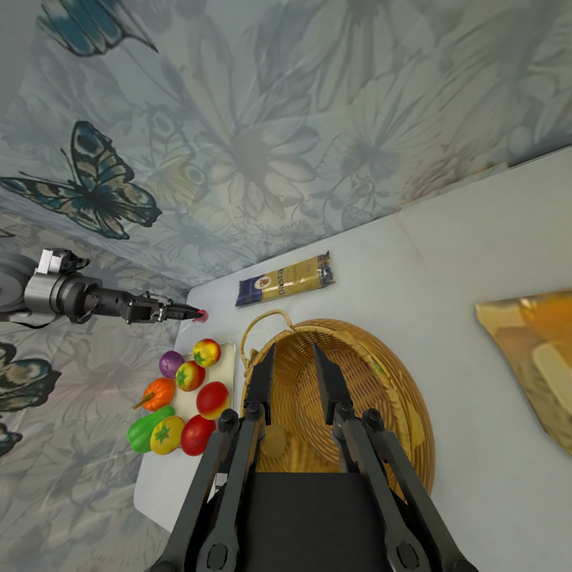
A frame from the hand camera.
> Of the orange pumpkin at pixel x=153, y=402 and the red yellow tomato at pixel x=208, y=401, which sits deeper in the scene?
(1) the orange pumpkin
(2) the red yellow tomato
1
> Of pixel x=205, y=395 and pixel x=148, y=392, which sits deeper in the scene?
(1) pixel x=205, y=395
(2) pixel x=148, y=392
2
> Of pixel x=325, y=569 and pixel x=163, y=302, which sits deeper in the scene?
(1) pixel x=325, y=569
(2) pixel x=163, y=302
2
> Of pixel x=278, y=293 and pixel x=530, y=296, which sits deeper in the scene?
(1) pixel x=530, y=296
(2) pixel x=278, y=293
2
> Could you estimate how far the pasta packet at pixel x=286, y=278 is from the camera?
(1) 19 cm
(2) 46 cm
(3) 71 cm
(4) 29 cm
2
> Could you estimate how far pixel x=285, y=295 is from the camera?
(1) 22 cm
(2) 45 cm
2
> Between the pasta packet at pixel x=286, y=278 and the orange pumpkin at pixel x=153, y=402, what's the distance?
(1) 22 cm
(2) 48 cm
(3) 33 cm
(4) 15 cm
2
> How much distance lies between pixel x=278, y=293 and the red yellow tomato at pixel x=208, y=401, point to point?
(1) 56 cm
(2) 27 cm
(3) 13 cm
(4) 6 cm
2
